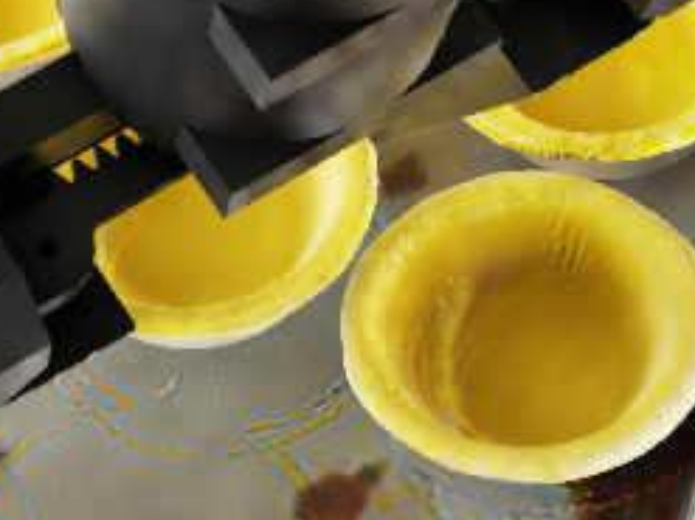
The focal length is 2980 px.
### how far away is the surface at (426, 437) from the camera in this shot
Answer in centimetres. Roughly is fine. Number only.
51

### Determine whether the surface at (310, 411) or the surface at (21, 265) is closer to the camera.
surface at (21, 265)

### What's the z-distance of the surface at (206, 32) from the camera (centimetres)? Roughly is fine. Number only.
39

### How far away does the surface at (552, 18) sit from the point where this was shot (centimetres)? Roughly is fine. Number only.
48

### More than 80 centimetres between the camera and the surface at (516, 15)?
no

### Let me know the depth of the surface at (327, 144). Answer in centimetres. Roughly is fine. Number only.
43

